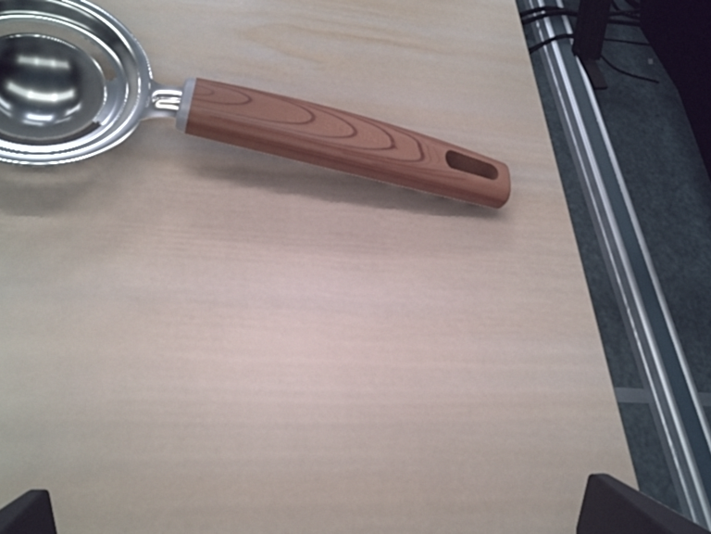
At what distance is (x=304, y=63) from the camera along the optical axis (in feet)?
0.841

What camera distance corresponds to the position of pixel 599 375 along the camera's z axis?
0.224m

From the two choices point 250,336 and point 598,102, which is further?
point 598,102

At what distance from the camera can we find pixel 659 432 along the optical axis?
3.100ft

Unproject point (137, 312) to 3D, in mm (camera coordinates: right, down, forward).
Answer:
(-67, 14, 193)

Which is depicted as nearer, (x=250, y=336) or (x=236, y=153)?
(x=250, y=336)

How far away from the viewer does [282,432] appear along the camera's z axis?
0.188 metres

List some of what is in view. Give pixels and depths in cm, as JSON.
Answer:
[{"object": "utensil", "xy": [17, 84], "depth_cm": 21.4}]

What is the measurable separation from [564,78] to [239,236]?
111.8cm

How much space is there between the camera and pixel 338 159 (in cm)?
21.6

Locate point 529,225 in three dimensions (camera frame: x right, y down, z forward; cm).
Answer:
(6.6, -1.6, 24.7)

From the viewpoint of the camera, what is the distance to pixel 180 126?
20.6 centimetres

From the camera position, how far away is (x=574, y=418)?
0.214 m

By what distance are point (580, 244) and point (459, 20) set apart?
0.851 m

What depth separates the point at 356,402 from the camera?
19.8 centimetres

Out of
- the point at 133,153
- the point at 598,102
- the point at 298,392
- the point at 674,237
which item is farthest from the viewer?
the point at 598,102

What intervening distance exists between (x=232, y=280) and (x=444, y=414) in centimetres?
8.0

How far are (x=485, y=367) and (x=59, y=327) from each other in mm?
135
